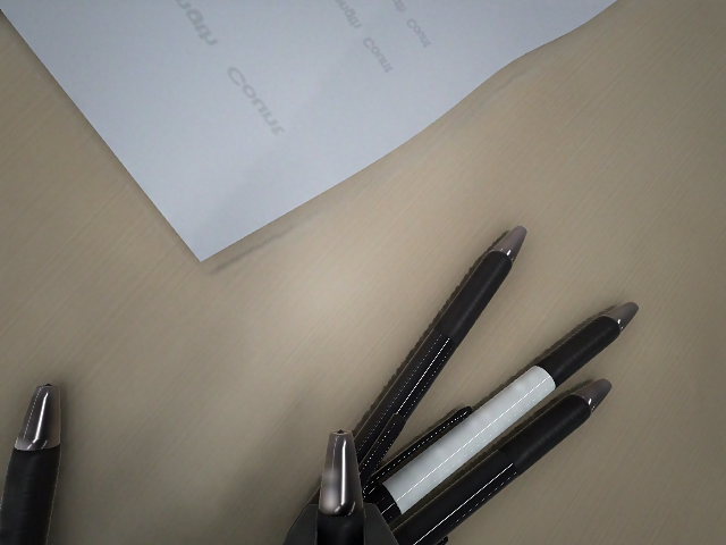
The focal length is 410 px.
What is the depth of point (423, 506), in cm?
13.8
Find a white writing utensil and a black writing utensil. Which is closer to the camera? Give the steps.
White writing utensil: at (591, 338), depth ~ 15.7 cm
Black writing utensil: at (390, 424), depth ~ 12.7 cm
Depths: 12.7 < 15.7
Closer to the camera: black writing utensil
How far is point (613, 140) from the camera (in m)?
0.187
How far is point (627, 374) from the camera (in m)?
0.174
